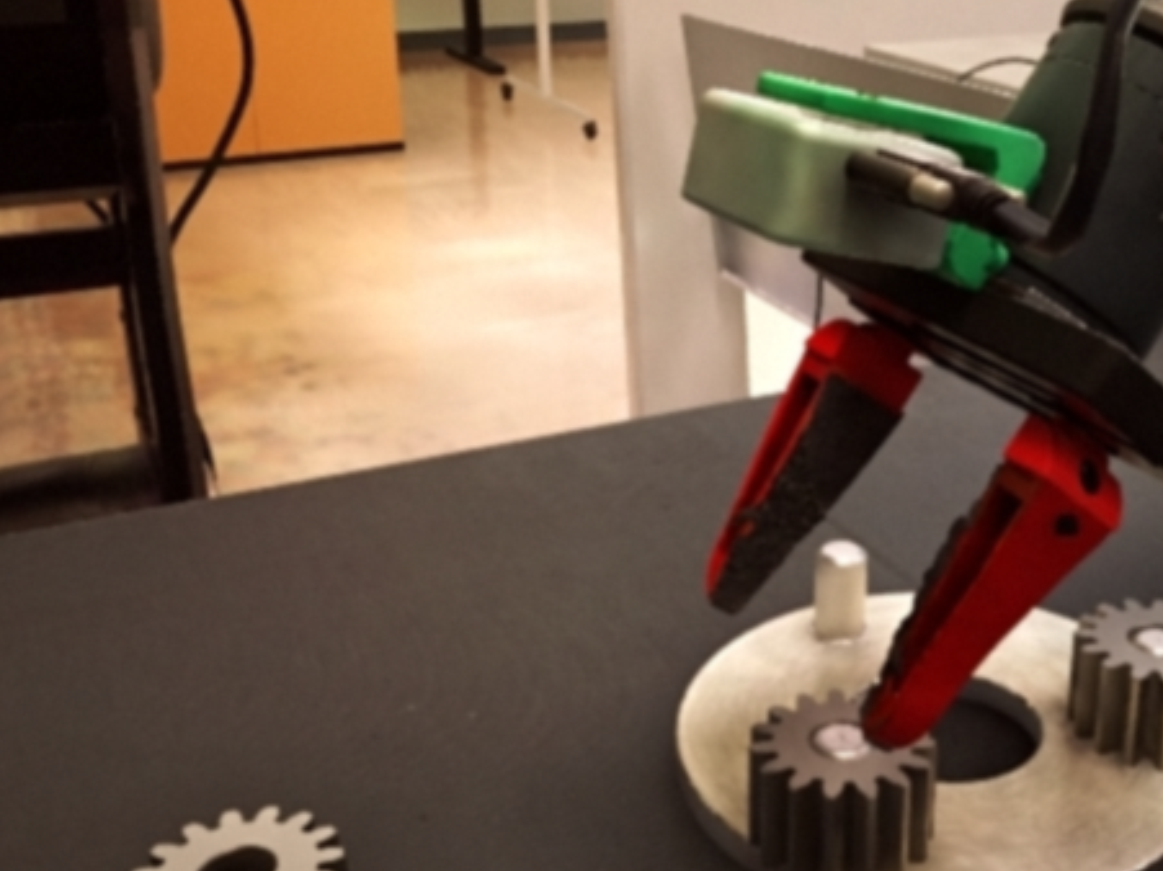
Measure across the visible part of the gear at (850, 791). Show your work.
Physical size ≈ 4.2 cm
Edge pixels: (748, 791), (935, 791)
Apparent size = 935 - 748 = 187 px
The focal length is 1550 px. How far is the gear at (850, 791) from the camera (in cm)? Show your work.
Distance = focal length × physical size / apparent size = 1550 × 4.2 / 187 = 34.8 cm
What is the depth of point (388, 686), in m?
0.426
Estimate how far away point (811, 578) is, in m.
0.489
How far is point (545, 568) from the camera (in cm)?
49.3
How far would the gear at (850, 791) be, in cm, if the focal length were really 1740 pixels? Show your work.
Distance = focal length × physical size / apparent size = 1740 × 4.2 / 187 = 39.1 cm
